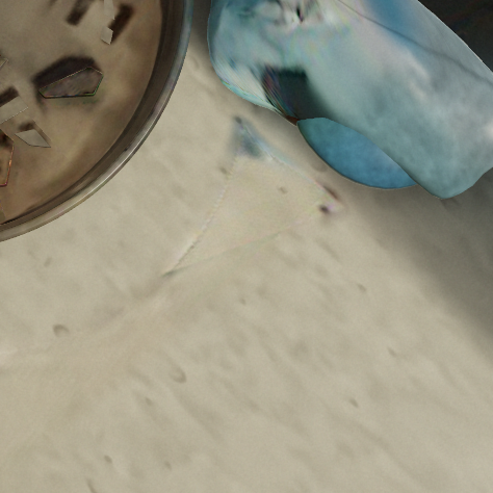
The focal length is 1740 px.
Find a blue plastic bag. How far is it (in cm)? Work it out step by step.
Pixel: (399, 111)
Endpoints: (312, 151), (425, 7)
Size in the image = √((425 - 312)² + (151 - 7)²) = 183 px
Actual size ≈ 8.2 cm
Distance = focal length · actual size / size in the image = 1740 · 8.2 / 183 = 78.0 cm
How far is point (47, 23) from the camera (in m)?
0.82
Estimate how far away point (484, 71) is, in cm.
77.0
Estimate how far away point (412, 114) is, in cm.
77.7
